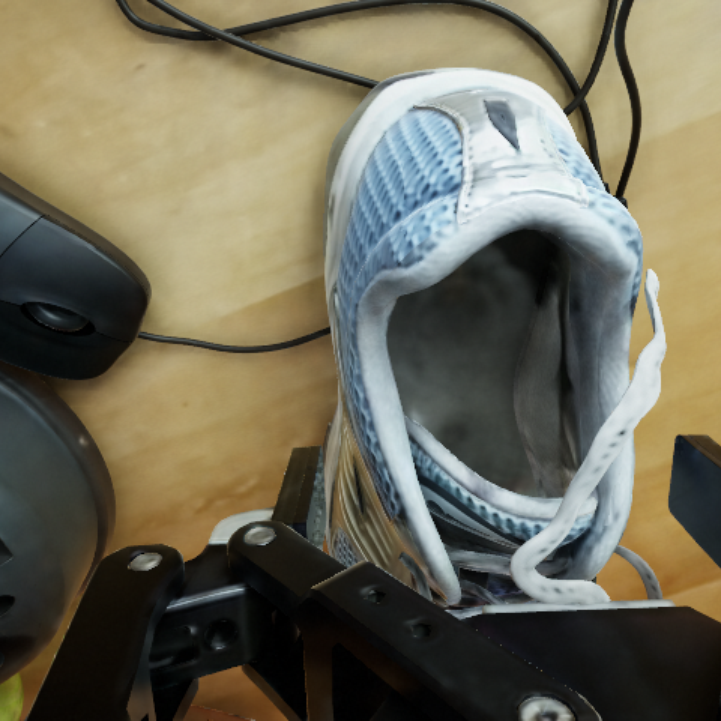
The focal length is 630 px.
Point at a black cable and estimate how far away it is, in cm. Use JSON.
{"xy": [265, 24], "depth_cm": 19.3}
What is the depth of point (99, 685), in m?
0.08
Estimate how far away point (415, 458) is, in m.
0.17
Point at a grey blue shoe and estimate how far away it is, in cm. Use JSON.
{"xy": [509, 236], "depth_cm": 19.6}
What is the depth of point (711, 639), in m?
0.09
